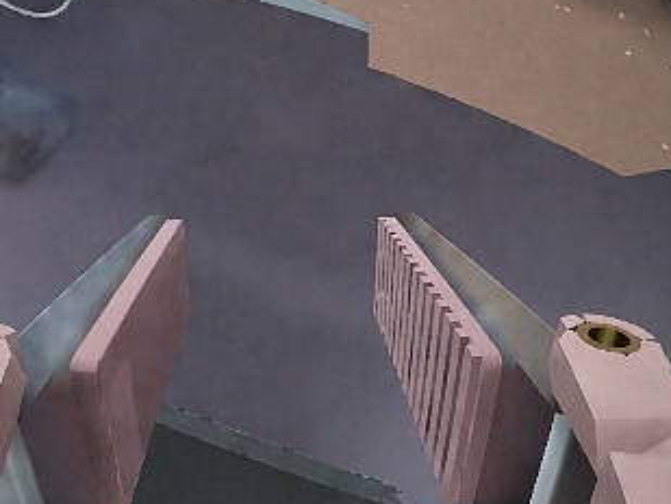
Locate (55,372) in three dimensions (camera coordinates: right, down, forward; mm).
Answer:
(-25, 10, 46)

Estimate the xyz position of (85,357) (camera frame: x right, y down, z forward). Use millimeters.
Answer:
(-24, 10, 51)

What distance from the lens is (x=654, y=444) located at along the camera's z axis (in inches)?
1.26

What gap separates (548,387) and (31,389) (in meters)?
0.044

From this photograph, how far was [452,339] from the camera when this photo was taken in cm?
6.1

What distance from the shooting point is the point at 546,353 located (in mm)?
53

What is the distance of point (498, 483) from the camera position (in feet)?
0.172

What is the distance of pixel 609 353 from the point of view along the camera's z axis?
0.138ft

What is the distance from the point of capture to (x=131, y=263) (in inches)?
3.03

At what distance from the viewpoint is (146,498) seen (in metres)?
0.518

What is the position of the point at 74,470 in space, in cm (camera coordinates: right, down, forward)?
(-2.5, 2.1, 4.8)

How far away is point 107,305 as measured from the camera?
64 mm

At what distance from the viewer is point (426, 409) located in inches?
2.77
